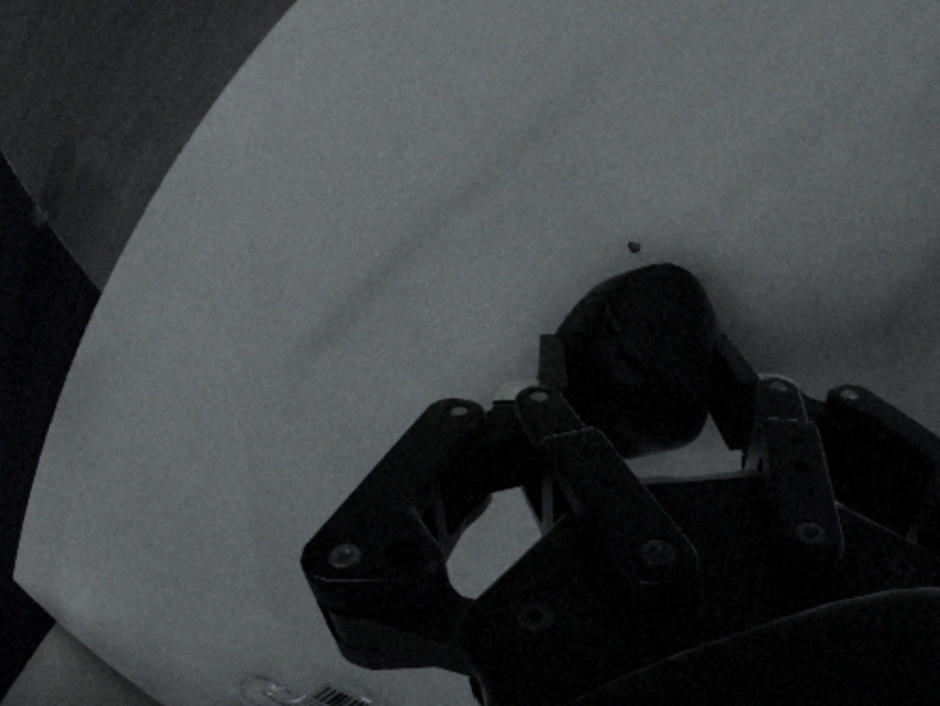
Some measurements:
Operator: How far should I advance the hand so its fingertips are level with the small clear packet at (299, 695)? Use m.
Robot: 0.006 m.
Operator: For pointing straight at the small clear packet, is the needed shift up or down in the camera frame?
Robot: Down.
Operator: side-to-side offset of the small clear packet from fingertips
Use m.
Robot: Left: 0.194 m.
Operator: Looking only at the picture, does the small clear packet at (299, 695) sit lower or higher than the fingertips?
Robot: Lower.
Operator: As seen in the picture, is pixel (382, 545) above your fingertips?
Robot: No.
